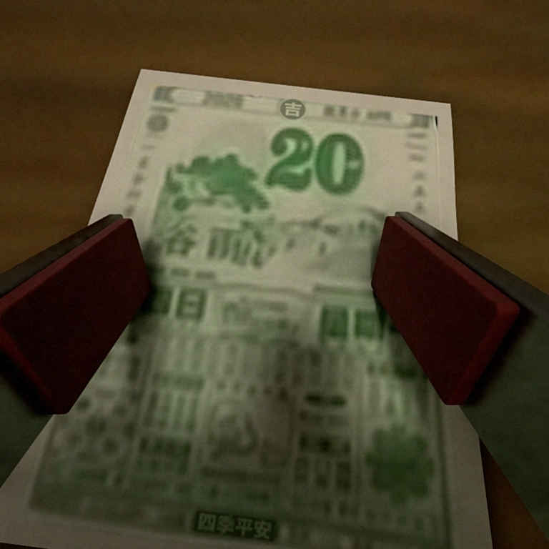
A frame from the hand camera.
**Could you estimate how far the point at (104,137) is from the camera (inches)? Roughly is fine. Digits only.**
4

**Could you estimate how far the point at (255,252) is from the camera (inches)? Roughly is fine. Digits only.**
3

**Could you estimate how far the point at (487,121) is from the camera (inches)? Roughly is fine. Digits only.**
4

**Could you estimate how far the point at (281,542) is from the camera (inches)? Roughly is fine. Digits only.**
3

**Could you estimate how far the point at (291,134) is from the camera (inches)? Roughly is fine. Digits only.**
4

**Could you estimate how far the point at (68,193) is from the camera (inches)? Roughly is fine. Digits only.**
4

